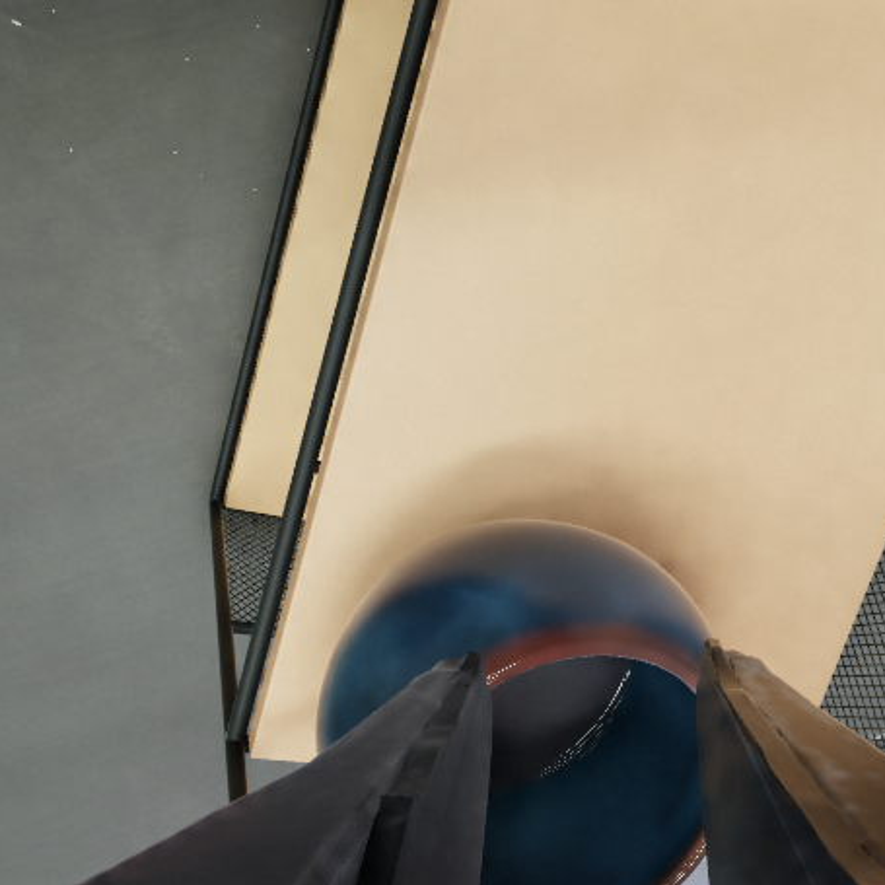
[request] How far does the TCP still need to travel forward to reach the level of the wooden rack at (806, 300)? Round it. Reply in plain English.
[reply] Close to 6 in.
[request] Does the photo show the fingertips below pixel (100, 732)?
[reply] No.
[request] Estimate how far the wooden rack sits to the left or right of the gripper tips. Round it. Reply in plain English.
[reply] It comes to 2 in right.
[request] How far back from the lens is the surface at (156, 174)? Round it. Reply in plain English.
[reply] Around 15 in.
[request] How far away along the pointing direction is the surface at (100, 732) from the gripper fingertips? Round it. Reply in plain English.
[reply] Roughly 7 in ahead of the tips.
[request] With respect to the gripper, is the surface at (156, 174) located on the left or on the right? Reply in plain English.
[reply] For the surface at (156, 174), it's left.
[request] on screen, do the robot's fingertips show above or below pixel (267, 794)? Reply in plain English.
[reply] In the picture, the robot's fingertips are above pixel (267, 794).
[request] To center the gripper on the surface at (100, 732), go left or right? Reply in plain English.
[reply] The answer is left.
